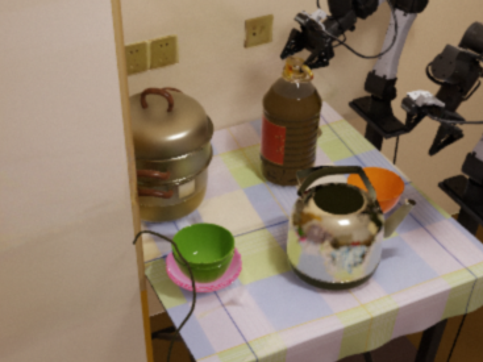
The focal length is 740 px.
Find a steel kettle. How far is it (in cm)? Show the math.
Position in the image: (341, 241)
Endpoints: (301, 280), (365, 172)
Apparent size = √((365 − 301)² + (280 − 172)²) = 126 px
True size ≈ 30.1 cm
Distance from the camera = focal length × true size / apparent size = 740 × 30.1 / 126 = 176.8 cm
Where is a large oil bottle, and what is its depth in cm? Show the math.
Position in the image: (286, 120)
Endpoints: (282, 185), (296, 59)
Apparent size = √((296 − 282)² + (185 − 59)²) = 127 px
True size ≈ 35.5 cm
Distance from the camera = focal length × true size / apparent size = 740 × 35.5 / 127 = 206.9 cm
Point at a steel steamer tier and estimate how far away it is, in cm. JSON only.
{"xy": [163, 170], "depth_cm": 182.6}
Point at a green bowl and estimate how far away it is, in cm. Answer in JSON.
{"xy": [202, 249], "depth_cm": 181.8}
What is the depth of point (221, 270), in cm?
172.1
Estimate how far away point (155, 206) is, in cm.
190.5
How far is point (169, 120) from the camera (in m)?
1.816
